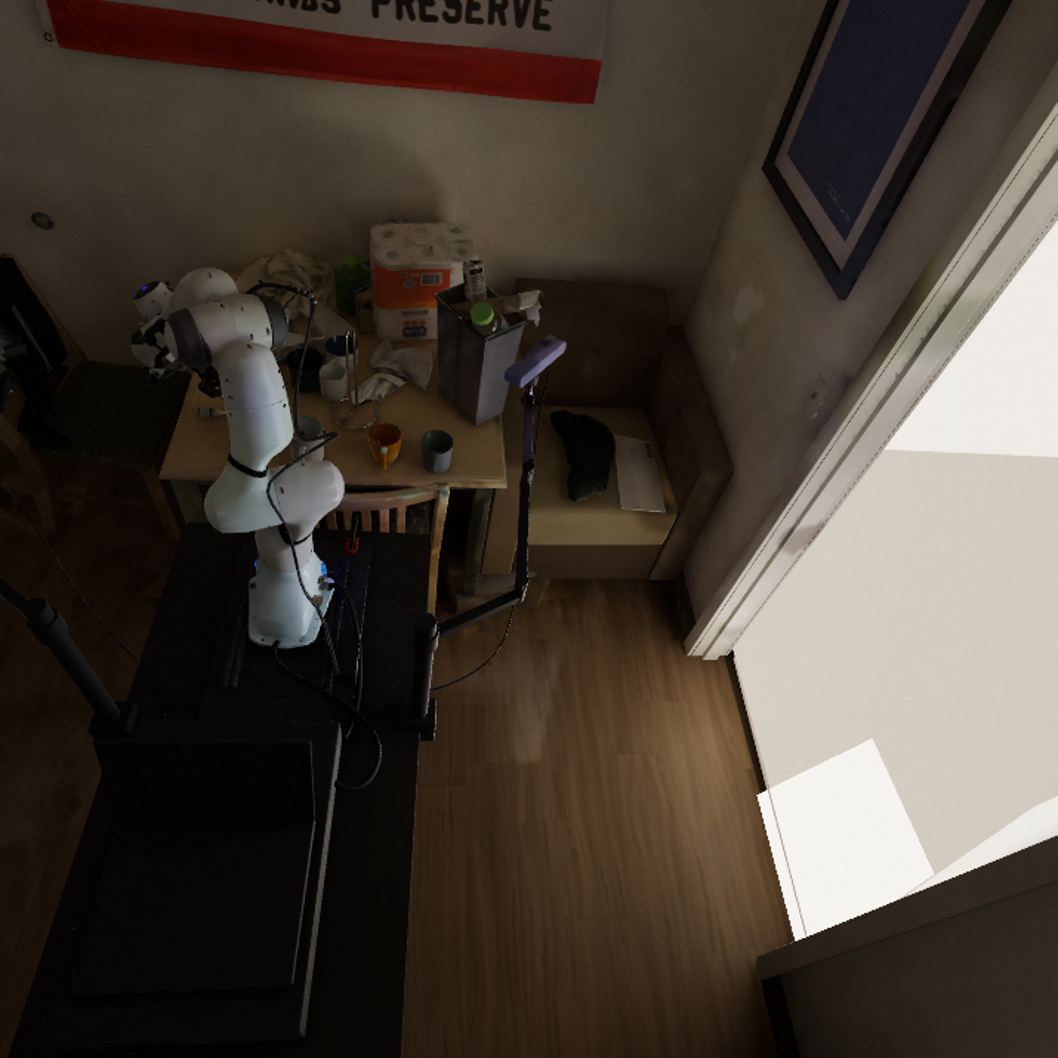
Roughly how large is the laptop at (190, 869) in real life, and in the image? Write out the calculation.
Real size: about 37.3 cm
Edge pixels: (190, 989), (192, 740)
Apparent size = sqrt((192 - 190)^2 + (989 - 740)^2) = 249 px
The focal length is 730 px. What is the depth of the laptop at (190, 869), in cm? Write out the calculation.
Depth = focal length * real size / apparent size = 730 * 37.3 / 249 = 109.4 cm
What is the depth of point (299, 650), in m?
1.60
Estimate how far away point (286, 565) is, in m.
1.50
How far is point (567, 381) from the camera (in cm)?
266.7
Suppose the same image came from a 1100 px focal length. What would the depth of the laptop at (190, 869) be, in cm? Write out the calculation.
Depth = focal length * real size / apparent size = 1100 * 37.3 / 249 = 164.8 cm
